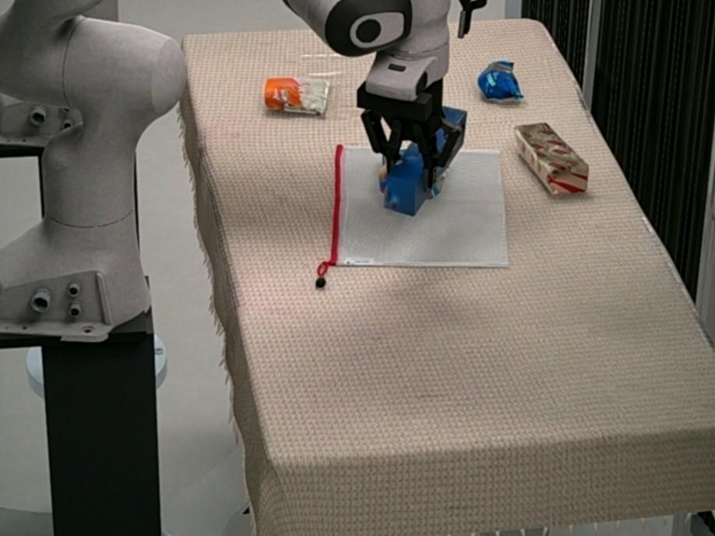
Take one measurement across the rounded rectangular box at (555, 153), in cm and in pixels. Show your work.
Physical size ≈ 5.9 cm
Opposite edges: (535, 171), (567, 144)
Apparent size = √((567 − 535)² + (171 − 144)²) = 42 px
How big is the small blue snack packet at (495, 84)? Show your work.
Physical size ≈ 5.8 cm
Opposite edges: (480, 89), (515, 78)
Apparent size = √((515 − 480)² + (89 − 78)²) = 37 px
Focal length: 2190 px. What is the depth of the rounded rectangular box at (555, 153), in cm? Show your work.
Depth = focal length × physical size / apparent size = 2190 × 5.9 / 42 = 307.6 cm
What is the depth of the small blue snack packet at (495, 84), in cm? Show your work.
Depth = focal length × physical size / apparent size = 2190 × 5.8 / 37 = 343.3 cm
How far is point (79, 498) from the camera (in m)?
2.838
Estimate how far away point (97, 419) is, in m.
2.781
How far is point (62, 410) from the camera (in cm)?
276.7
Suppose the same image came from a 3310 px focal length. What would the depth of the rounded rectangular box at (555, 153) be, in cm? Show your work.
Depth = focal length × physical size / apparent size = 3310 × 5.9 / 42 = 465.0 cm
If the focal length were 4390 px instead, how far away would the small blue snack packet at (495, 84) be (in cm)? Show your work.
Depth = focal length × physical size / apparent size = 4390 × 5.8 / 37 = 688.2 cm
